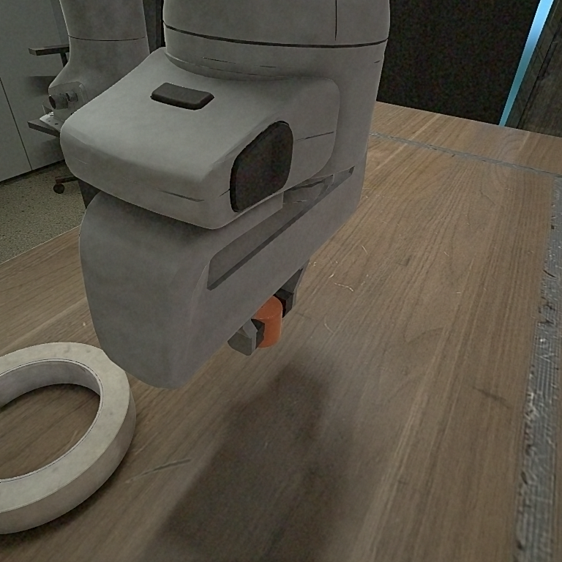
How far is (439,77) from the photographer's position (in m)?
1.819

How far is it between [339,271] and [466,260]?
142mm

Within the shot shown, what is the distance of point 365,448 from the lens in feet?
0.853

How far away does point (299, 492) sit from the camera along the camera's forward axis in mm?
237

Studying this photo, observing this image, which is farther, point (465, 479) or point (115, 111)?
point (465, 479)

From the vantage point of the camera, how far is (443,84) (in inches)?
71.66

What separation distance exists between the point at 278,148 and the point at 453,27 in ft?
6.558

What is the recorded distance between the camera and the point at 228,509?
22.7cm

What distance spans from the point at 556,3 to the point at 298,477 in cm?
198.2

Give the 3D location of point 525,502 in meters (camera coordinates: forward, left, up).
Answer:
(0.238, -0.143, -0.129)

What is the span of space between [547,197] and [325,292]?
0.396 meters

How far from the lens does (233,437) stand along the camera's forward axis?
10.31 inches

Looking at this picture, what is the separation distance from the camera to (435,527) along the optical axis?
0.739 ft

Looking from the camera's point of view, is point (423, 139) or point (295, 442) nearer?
point (295, 442)

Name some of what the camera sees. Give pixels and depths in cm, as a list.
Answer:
- cream tape roll (114, 413): 24.4 cm

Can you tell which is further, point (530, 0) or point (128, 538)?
point (530, 0)

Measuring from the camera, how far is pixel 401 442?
0.867ft

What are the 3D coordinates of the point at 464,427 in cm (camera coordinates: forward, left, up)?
(27.5, -12.4, -9.9)
